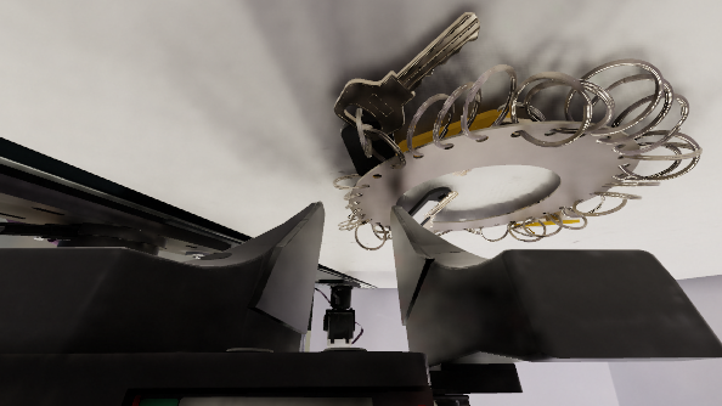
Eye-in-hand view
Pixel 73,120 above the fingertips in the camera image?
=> Yes.
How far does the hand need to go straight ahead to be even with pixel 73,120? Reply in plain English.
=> Along where the gripper points, the separation between its tips and pixel 73,120 is 0.4 inches.
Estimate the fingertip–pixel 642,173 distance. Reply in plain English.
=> The distance from the fingertips to pixel 642,173 is 6.1 inches.
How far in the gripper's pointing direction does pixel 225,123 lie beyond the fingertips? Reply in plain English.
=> In the gripper's forward direction, the gap from the tips to pixel 225,123 measures 0.3 inches.
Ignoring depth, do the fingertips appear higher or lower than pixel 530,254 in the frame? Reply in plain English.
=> The fingertips are higher in the frame.
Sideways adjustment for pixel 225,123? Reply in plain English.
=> To line the gripper up with pixel 225,123, it needs to move 2.0 inches left.
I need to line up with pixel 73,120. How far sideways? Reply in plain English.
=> To line the gripper up with pixel 73,120, it needs to move 4.6 inches left.
